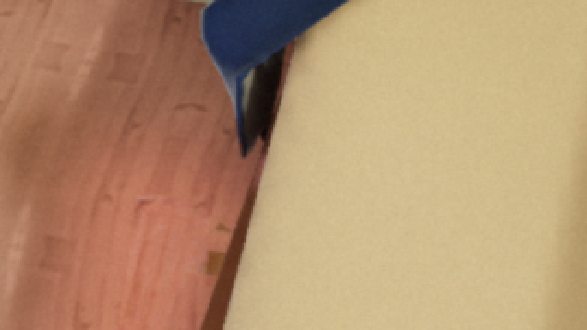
I'd like to know the distance between pixel x=447, y=187 and pixel x=248, y=98. (Unit: centimeters)
Answer: 20.6 cm
Pixel x=447, y=223 is how far from the camera, in centimeters?
Answer: 78.6 cm
Q: distance between pixel x=246, y=72 and pixel x=296, y=141, in centimeters?
Answer: 7.3 cm
Estimate depth: pixel x=246, y=72. (Unit: centimeters)
Answer: 83.2 cm
Is pixel x=467, y=306 more distant from the camera than 60 cm? Answer yes or no.
Answer: yes
